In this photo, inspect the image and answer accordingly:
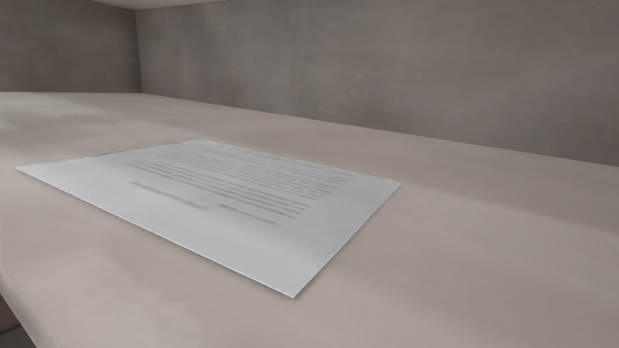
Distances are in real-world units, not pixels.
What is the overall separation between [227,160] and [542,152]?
38.8cm

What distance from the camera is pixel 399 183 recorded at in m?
0.218

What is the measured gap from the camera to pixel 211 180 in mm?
195

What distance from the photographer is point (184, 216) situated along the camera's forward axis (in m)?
0.143

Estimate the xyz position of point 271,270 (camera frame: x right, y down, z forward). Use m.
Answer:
(-0.014, 0.035, 0.108)

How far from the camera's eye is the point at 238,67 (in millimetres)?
638

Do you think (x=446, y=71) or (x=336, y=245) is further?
(x=446, y=71)

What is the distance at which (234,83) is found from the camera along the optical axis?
0.655 m

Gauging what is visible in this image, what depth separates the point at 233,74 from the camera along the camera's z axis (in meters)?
0.651

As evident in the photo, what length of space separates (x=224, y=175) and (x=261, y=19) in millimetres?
481

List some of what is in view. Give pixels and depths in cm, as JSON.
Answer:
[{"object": "white printed paper", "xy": [303, 228], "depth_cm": 14.1}]

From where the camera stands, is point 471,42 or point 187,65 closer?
point 471,42

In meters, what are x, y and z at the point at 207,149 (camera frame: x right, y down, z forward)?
(-0.093, -0.022, 0.273)

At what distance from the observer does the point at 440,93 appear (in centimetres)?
43.2

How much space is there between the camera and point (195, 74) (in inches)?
28.35

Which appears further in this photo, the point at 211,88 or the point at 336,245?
the point at 211,88

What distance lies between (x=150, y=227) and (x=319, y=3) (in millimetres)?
494

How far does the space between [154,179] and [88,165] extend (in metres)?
0.058
